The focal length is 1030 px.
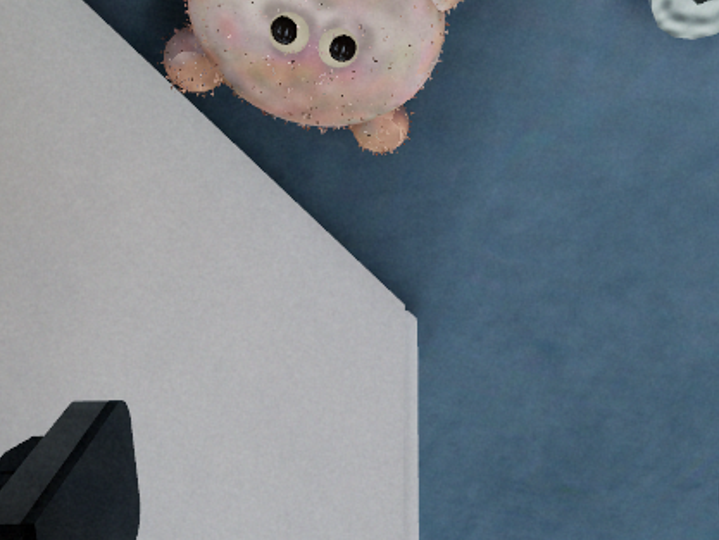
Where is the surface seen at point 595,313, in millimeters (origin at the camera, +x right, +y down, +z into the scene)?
(87, 16, 375)

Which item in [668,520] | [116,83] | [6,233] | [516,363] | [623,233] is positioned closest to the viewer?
[6,233]

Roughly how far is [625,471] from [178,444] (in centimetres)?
25.4

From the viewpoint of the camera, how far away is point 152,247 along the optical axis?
10.65 inches

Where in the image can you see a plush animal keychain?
[347, 33]

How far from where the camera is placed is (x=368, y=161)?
0.335 m

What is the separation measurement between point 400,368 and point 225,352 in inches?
3.54

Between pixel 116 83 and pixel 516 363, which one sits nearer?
pixel 116 83

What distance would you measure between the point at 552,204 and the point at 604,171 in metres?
0.021

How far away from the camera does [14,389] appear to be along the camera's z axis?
0.693 feet

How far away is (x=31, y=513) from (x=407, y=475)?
0.213 m

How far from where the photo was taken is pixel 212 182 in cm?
30.9

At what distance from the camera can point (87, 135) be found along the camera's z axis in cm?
27.2

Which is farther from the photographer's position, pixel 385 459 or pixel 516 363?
pixel 516 363

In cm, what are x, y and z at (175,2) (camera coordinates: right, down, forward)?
(-5.2, -7.6, 30.2)

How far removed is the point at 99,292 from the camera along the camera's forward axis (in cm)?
24.6

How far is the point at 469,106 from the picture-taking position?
0.320m

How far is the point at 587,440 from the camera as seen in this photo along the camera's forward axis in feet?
1.388
